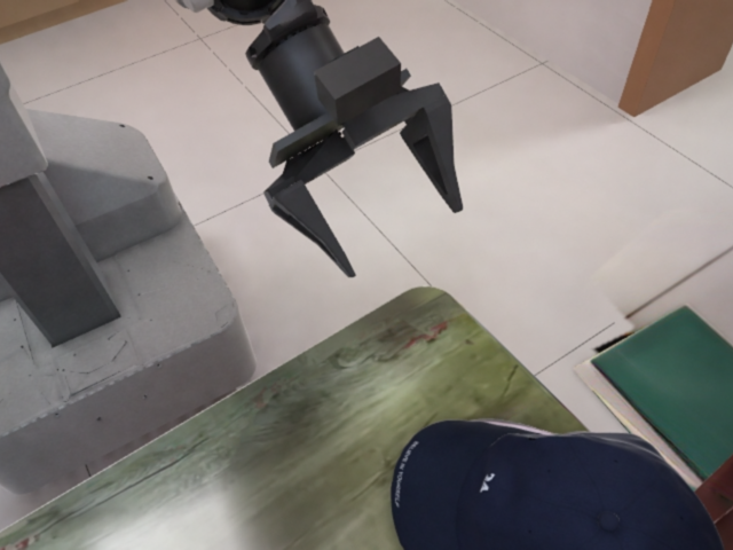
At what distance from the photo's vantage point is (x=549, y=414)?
71.0 centimetres

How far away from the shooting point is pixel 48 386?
102.7 centimetres

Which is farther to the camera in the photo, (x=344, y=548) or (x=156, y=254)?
(x=156, y=254)

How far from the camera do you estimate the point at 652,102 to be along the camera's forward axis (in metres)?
1.784

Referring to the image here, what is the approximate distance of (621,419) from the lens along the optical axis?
1.218m

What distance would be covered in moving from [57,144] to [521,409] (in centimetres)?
89.6

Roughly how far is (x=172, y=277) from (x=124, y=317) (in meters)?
0.111

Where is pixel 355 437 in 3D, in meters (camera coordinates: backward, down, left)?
(-0.702, 0.180, 0.012)

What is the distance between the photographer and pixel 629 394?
4.101ft

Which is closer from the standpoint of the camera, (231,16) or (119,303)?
(231,16)

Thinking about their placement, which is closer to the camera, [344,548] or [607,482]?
[607,482]

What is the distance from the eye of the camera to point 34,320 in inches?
40.25

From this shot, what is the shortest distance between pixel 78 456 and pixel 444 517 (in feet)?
2.587

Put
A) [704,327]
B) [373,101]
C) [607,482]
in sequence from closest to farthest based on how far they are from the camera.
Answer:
[373,101]
[607,482]
[704,327]

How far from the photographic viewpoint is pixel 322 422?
71.5cm

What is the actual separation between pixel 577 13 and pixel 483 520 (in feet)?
5.393

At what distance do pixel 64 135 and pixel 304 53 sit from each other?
34.98 inches

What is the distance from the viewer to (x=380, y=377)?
74.8 cm

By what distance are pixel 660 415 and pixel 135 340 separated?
98.1cm

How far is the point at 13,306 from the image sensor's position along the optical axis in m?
1.133

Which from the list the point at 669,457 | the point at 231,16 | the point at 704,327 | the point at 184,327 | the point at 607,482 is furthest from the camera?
the point at 704,327

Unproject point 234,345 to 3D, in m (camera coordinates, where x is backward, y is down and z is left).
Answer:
(-1.131, 0.126, 0.237)

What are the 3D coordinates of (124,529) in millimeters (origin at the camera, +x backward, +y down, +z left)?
(-649, 263, 250)
